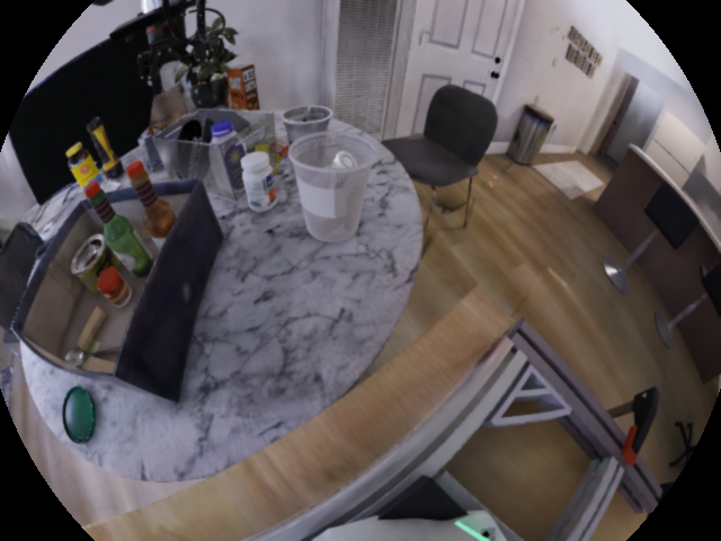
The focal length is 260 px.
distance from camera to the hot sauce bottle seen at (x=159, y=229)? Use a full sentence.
The distance between the camera and the hot sauce bottle seen at (x=159, y=229) comes out to 276 mm.
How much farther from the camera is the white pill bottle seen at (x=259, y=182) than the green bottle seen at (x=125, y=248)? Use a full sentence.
Depth-wise, the white pill bottle seen at (x=259, y=182) exceeds the green bottle seen at (x=125, y=248) by 111 mm.
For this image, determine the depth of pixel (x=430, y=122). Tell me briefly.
The depth of pixel (x=430, y=122) is 1262 mm.
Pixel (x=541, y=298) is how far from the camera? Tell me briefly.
Measured from the camera, pixel (x=541, y=298) is 1285 mm away.
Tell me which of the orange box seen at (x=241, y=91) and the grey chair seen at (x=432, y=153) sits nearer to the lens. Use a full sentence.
Weighing the orange box seen at (x=241, y=91) against the grey chair seen at (x=432, y=153) for camera distance, the nearer is the orange box.
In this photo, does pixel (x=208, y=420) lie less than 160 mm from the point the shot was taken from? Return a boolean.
False
